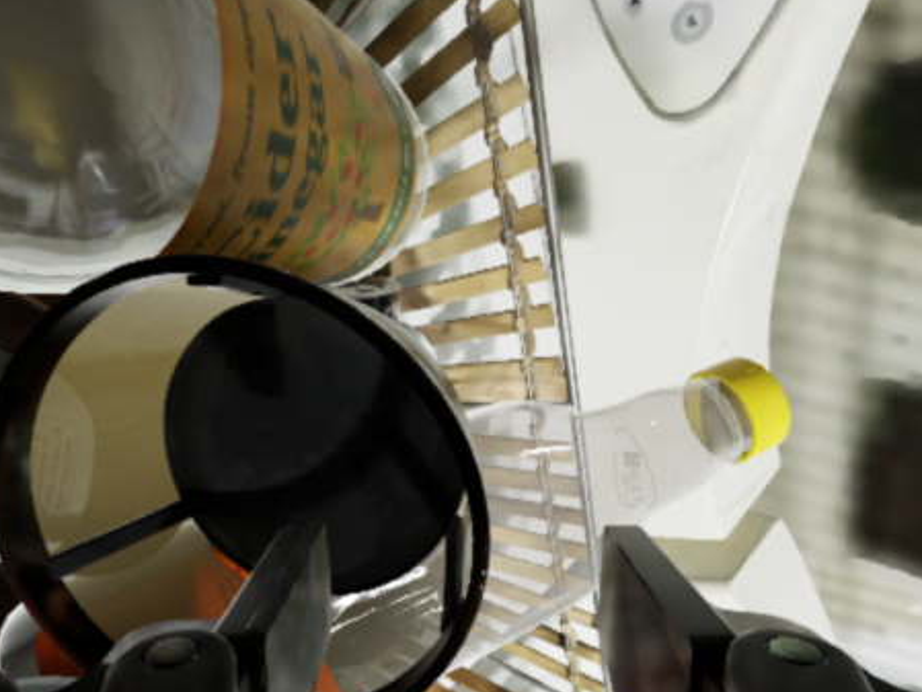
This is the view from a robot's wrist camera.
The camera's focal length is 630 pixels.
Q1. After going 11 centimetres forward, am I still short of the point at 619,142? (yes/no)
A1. yes

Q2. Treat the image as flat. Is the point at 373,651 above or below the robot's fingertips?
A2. below

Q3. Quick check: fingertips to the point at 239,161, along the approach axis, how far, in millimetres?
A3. approx. 8 millimetres

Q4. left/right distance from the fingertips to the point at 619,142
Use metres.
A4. right: 0.088 metres

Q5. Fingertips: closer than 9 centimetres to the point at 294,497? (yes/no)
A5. yes

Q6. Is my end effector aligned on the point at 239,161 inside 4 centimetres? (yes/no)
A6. no

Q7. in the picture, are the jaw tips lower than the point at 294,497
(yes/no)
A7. yes

